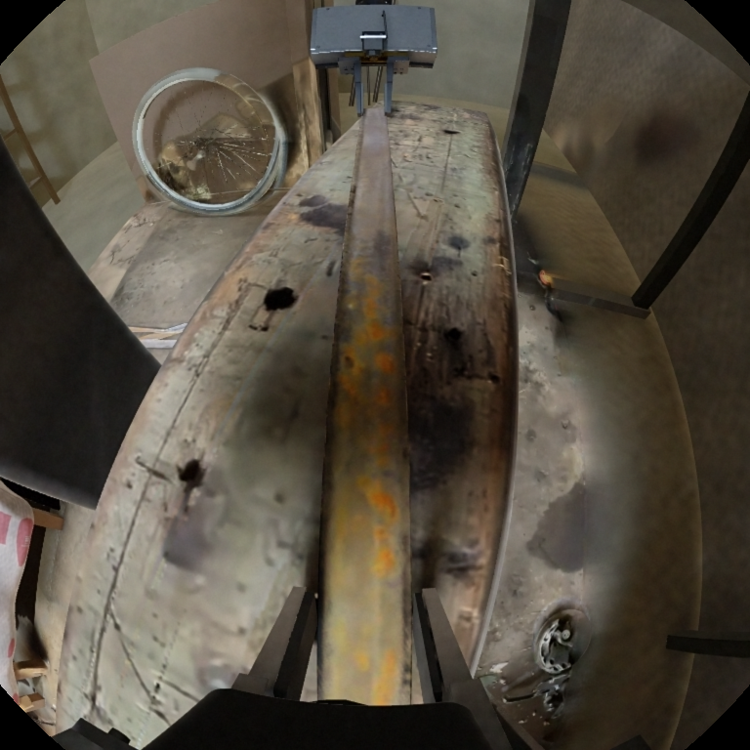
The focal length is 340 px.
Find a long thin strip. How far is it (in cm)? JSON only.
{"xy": [383, 589], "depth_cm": 9.4}
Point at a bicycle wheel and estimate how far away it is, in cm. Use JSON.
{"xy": [256, 105], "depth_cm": 73.1}
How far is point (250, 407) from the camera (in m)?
0.13
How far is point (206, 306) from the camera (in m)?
0.16
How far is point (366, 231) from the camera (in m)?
0.18
